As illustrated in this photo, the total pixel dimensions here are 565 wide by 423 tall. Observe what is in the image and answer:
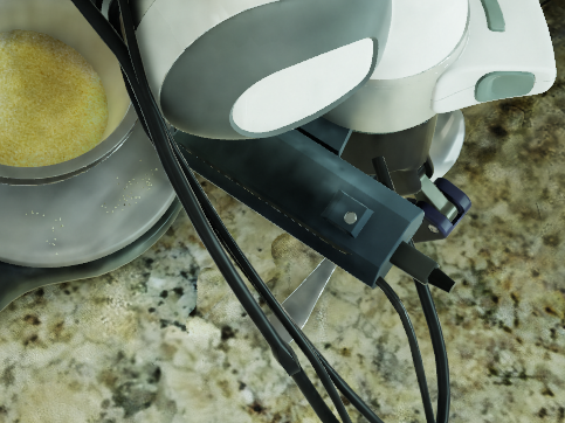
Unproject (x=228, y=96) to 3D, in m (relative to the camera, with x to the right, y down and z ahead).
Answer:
(-0.022, -0.048, 0.650)

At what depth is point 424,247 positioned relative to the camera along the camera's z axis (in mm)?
967

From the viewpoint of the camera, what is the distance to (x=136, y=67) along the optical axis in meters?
0.66

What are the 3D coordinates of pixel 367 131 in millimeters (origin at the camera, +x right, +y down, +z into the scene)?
(42, -40, 773)

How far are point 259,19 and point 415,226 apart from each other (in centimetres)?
16.4

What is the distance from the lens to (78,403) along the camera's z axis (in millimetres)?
908

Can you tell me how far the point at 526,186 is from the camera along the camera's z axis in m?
0.99

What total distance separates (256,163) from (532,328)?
0.26m

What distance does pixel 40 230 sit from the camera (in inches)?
36.82

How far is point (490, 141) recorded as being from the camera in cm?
100.8

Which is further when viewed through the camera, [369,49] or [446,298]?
[446,298]

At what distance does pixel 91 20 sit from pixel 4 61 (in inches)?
12.07

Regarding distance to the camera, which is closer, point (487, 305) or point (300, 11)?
point (300, 11)

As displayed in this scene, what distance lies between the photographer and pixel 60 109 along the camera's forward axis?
0.94 metres

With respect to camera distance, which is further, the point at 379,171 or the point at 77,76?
the point at 77,76

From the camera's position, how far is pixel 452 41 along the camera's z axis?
738 mm

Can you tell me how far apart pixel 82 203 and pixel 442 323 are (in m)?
0.23

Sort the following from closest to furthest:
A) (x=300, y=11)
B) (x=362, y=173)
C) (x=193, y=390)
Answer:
(x=300, y=11) < (x=362, y=173) < (x=193, y=390)

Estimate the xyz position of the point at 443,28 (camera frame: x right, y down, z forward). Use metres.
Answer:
(0.075, -0.085, 0.727)

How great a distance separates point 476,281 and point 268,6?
363mm

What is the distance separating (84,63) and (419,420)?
0.981ft

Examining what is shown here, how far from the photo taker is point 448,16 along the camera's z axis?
723 millimetres

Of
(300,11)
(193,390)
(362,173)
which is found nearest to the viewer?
(300,11)
